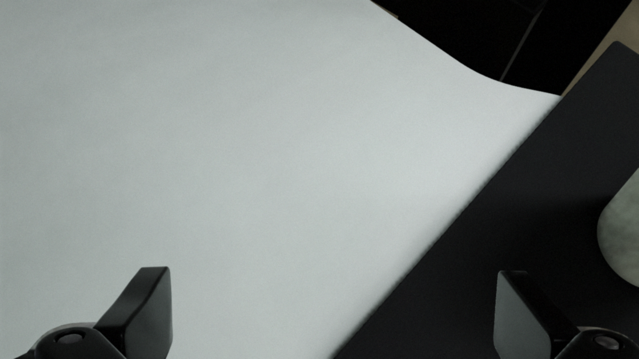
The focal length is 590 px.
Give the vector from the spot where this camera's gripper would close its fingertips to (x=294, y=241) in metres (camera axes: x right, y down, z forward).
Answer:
(-0.018, 0.008, 0.189)

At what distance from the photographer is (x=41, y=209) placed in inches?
14.30

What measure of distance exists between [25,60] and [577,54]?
0.604 meters

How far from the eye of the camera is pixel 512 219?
1.163 feet

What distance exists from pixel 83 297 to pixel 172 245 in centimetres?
5.8

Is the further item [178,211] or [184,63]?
[184,63]

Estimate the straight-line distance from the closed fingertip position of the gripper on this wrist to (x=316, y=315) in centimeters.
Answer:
17.9

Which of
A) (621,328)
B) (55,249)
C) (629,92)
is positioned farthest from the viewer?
(629,92)

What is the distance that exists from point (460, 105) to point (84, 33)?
0.263m

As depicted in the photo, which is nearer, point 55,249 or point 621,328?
point 621,328

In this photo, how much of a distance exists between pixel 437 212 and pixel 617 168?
116mm

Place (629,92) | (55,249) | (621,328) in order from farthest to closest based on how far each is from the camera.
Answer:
(629,92)
(55,249)
(621,328)

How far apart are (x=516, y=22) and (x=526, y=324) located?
2.704 feet

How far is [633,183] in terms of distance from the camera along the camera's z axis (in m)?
0.304

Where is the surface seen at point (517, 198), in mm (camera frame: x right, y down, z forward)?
(120, 11, 360)

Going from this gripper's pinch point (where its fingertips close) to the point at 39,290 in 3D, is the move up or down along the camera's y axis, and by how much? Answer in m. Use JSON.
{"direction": "down", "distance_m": 0.035}

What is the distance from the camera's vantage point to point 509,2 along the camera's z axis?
854mm

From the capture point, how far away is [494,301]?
33.5 centimetres

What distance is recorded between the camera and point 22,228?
359mm

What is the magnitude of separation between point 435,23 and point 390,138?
0.674m

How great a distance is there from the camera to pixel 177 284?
0.347m

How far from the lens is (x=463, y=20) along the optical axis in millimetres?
947

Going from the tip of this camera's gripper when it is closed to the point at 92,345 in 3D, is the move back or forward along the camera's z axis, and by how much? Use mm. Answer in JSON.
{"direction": "back", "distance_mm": 61}

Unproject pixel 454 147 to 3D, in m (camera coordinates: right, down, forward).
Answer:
(0.087, -0.021, 0.383)

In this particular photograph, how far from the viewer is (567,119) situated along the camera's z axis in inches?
14.98

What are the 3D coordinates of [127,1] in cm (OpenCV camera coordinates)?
(-13.7, -12.7, 42.4)
